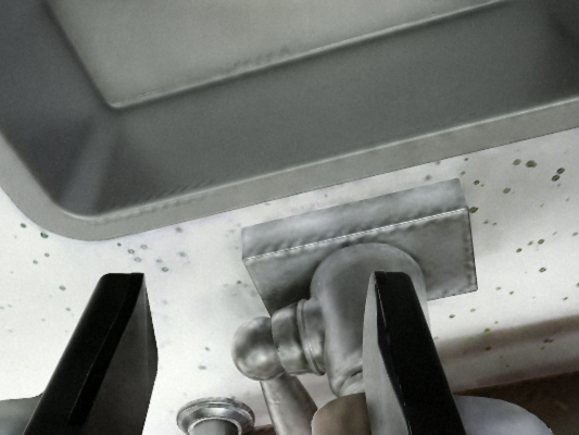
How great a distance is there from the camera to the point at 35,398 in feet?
0.246

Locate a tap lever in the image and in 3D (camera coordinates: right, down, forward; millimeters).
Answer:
(256,353), at (-12, 52, 222)

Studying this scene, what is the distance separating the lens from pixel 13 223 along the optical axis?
24.0cm

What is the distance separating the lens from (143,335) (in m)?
0.094

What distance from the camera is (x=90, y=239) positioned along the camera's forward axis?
245mm

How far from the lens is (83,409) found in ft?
0.229

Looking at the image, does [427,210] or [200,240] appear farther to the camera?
[200,240]

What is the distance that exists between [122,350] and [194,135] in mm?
179

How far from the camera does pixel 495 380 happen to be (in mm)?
332

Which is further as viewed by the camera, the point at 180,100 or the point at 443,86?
the point at 180,100

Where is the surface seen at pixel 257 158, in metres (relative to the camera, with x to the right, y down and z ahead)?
(-0.012, -0.023, 0.232)

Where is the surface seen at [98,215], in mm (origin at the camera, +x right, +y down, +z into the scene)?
(-78, -1, 237)

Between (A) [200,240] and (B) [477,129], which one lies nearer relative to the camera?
(B) [477,129]

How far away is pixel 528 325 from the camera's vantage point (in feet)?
0.979

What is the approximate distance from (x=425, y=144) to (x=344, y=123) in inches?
1.29

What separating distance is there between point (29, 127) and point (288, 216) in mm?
106

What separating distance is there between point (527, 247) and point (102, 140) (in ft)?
0.642

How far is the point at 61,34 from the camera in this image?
25.2cm
